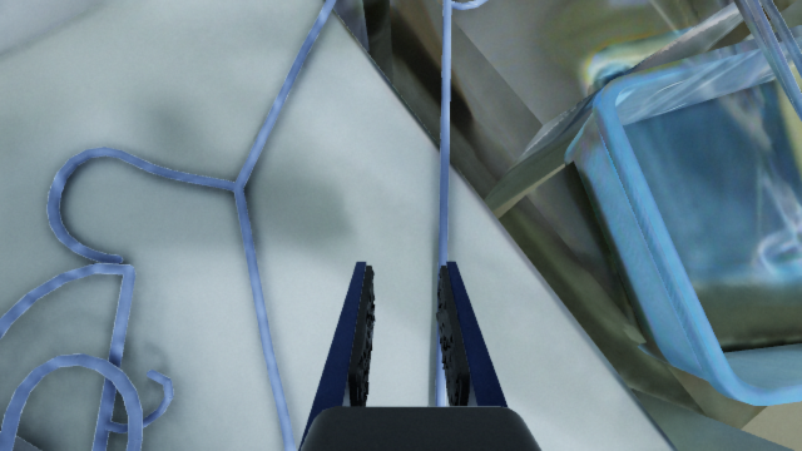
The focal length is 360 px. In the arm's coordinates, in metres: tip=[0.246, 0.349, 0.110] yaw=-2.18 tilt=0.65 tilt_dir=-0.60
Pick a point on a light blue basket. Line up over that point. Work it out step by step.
Light blue basket: at (733, 69)
Spot straight below the gripper: (405, 294)
Error right in the image ≈ 0.242 m
Error up in the image ≈ 0.162 m
Image right, in the arm's axes = (cos(yaw), sin(yaw)) = (cos(-2.18), sin(-2.18)) = (-0.572, -0.820)
Image up, in the arm's axes = (-sin(yaw), cos(yaw)) = (0.820, -0.572)
Move = error right × image right + error up × image up = 0.242 × (-0.572, -0.820) + 0.162 × (0.820, -0.572) = (-0.006, -0.291) m
Goal = tip + move = (0.246, 0.349) + (-0.006, -0.291) = (0.240, 0.058) m
Length of the move = √((-0.006)² + (-0.291)²) = 0.291 m
Lined up before moving (within 0.02 m)? 0.291 ≥ 0.02, so no
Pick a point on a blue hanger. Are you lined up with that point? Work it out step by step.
Blue hanger: at (276, 390)
Spot straight below the gripper: (405, 294)
Error right in the image ≈ -0.067 m
Error up in the image ≈ -0.048 m
Image right, in the arm's axes = (cos(yaw), sin(yaw)) = (cos(-2.18), sin(-2.18)) = (-0.572, -0.820)
Image up, in the arm's axes = (-sin(yaw), cos(yaw)) = (0.820, -0.572)
Move = error right × image right + error up × image up = -0.067 × (-0.572, -0.820) + (-0.048) × (0.820, -0.572) = (-0.001, 0.082) m
Goal = tip + move = (0.246, 0.349) + (-0.001, 0.082) = (0.245, 0.431) m
Length of the move = √((-0.001)² + 0.082²) = 0.082 m
Lined up (within 0.02 m)? 0.082 ≥ 0.02, so no
